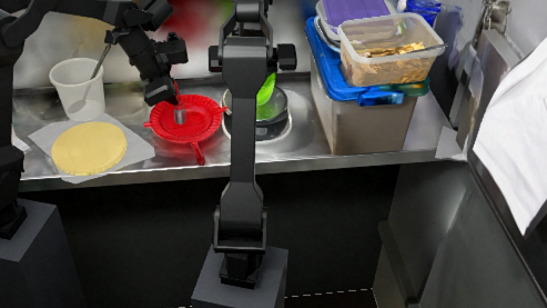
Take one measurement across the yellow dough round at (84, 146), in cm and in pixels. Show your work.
Physical size: about 15.2 cm
Edge pixels: (52, 146), (123, 146)
Size in the image = 123 - 52 = 71 px
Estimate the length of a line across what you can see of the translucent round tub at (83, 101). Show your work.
Physical size: about 14.6 cm
Edge pixels: (76, 58), (78, 121)
Size in the image = sqrt((78 - 76)^2 + (121 - 58)^2) = 63 px
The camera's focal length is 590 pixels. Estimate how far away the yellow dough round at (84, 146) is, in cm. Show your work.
Depth = focal length * physical size / size in the image = 590 * 15.2 / 71 = 126.3 cm
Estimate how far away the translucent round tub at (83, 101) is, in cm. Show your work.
Depth = focal length * physical size / size in the image = 590 * 14.6 / 63 = 136.7 cm
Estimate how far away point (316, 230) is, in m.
1.945
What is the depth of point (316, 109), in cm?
139.5
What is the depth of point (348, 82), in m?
1.156
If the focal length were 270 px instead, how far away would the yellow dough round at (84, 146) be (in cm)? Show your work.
Depth = focal length * physical size / size in the image = 270 * 15.2 / 71 = 57.8 cm
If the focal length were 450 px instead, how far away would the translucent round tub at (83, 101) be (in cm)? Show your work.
Depth = focal length * physical size / size in the image = 450 * 14.6 / 63 = 104.3 cm
